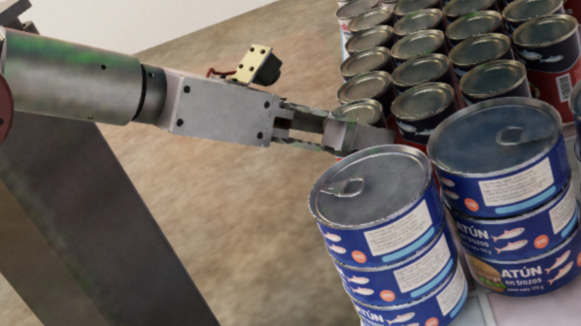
The picture puts the food can located at (358, 26) at a depth of 0.768 metres.
Measured point to point, pixel (553, 75) and the food can located at (358, 26) are 0.252 metres apart.
Seen from the camera, pixel (236, 188) lies at a depth of 1.892 metres.
Measured from the camera, the closer of pixel (103, 79) and pixel (553, 75) is pixel (103, 79).
From pixel (103, 79) to pixel (236, 188) it is 1.470 metres.
The camera is separated from pixel (554, 204) by 0.431 metres.
